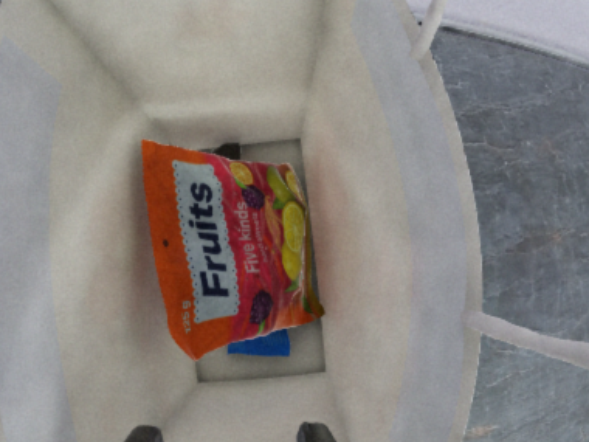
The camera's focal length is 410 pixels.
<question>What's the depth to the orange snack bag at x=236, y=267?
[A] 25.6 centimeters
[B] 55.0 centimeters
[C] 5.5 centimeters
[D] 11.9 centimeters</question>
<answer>[A] 25.6 centimeters</answer>
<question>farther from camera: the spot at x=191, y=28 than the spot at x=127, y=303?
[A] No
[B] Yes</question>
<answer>[A] No</answer>
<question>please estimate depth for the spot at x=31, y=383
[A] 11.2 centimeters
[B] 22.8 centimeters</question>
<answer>[A] 11.2 centimeters</answer>
